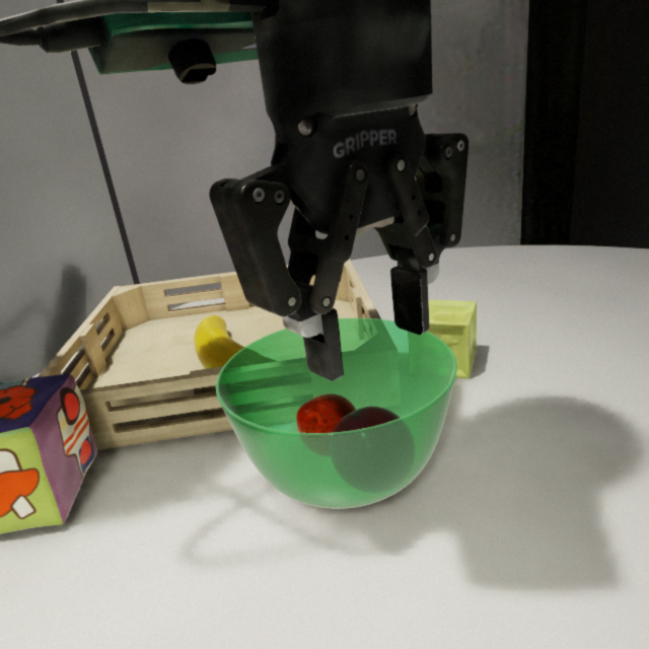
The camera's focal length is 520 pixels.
Out of the surface at <537, 226> and the surface at <97, 82>, which one is the farther away? Use a full sentence. -> Depth comparison of the surface at <537, 226> and the surface at <97, 82>: the farther is the surface at <537, 226>.
Estimate the distance between the camera and the surface at <549, 465>. Report lengths in cm. Use a full sentence. -> The camera is separated from the surface at <549, 465> by 35.1 centimetres.
need distance the surface at <362, 535> to the surface at <179, 232>
Report lengths in cm. Use a full sentence. -> Measured in 3D, the distance from the surface at <362, 535> to the surface at <179, 232> is 106.7 centimetres.
Tell me the distance between the camera and the surface at <362, 535>. Report lengths in cm. Use a full sentence. -> Along the camera's viewing axis, the surface at <362, 535> is 31.3 centimetres out.
Where along the depth axis is the surface at <23, 585>, counting from the camera, in cm? Use a full sentence. -> The surface at <23, 585> lies at roughly 30.5 centimetres from the camera.
What's the depth of the surface at <136, 0> in this frame, in cm? Use a full sentence. -> The surface at <136, 0> has a depth from the camera of 17.0 centimetres.
For this image, determine the depth of the surface at <179, 232>. Report lengths in cm. Use a full sentence. -> From the viewpoint of this photo, the surface at <179, 232> is 125.2 centimetres away.
